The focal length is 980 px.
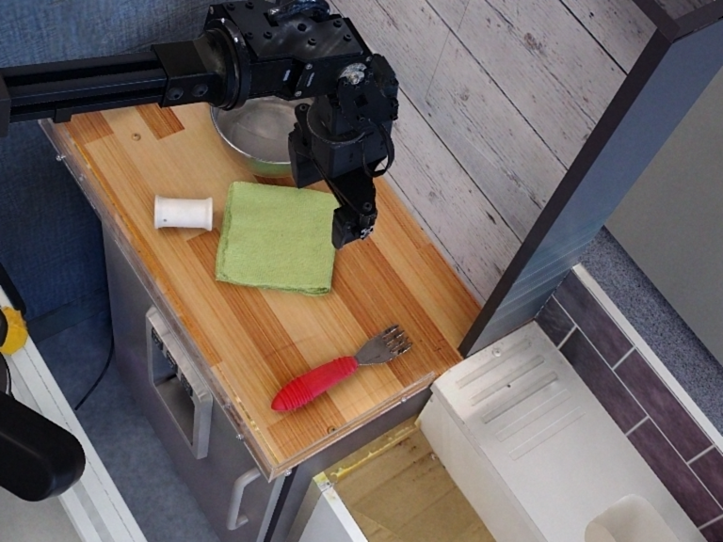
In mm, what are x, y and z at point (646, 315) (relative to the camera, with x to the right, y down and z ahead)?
(466, 73, 1609)

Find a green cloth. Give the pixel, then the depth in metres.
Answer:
(281,244), 0.899 metres

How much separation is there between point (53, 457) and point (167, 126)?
580mm

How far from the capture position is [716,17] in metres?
0.53

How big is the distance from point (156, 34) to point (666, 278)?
0.91 m

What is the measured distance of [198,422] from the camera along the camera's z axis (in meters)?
1.01

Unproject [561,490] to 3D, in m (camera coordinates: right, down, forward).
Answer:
(0.170, 0.187, 0.837)

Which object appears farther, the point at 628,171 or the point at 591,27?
the point at 628,171

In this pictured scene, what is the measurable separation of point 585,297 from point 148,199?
0.40 metres

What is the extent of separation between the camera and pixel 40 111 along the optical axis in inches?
19.02

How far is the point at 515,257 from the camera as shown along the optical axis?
738 millimetres

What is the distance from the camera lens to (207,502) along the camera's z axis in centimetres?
124.1

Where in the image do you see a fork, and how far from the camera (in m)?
(297, 391), 0.826 m

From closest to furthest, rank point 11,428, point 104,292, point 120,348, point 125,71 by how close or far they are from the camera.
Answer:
1. point 11,428
2. point 125,71
3. point 120,348
4. point 104,292

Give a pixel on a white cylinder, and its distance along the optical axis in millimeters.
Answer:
(171,213), 872 millimeters

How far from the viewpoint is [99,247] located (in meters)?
1.31

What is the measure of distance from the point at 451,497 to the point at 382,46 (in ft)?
1.40

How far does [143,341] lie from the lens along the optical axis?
1.12 metres

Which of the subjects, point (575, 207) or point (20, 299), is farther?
point (20, 299)

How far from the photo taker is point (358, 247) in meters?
0.92
